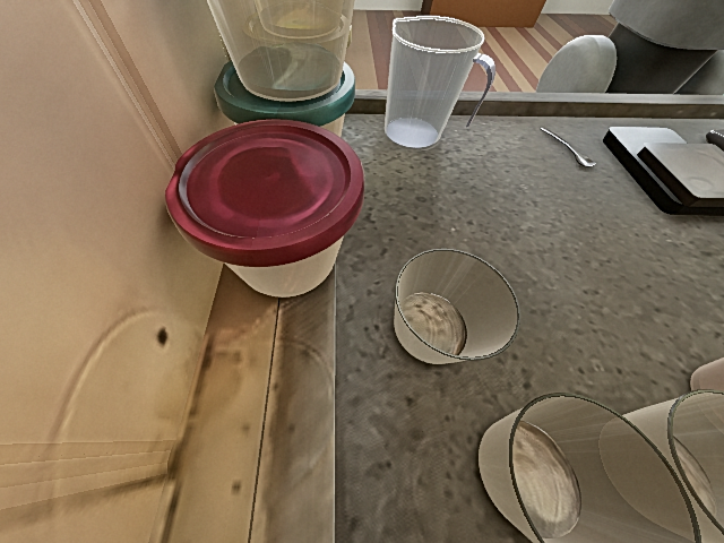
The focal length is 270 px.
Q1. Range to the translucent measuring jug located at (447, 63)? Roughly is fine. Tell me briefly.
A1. That's 10 in.

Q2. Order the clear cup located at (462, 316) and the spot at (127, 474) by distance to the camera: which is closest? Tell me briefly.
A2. The spot at (127, 474) is nearer.

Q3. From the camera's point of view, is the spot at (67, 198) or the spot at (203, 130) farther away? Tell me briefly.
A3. The spot at (203, 130) is the farther one.

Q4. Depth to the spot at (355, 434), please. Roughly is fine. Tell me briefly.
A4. 7 in or so.

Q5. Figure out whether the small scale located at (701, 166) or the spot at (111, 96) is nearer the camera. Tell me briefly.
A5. The spot at (111, 96) is closest.

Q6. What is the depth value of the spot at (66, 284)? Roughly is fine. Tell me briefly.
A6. The depth is 2 in.

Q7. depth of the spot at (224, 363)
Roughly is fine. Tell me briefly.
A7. About 5 in.

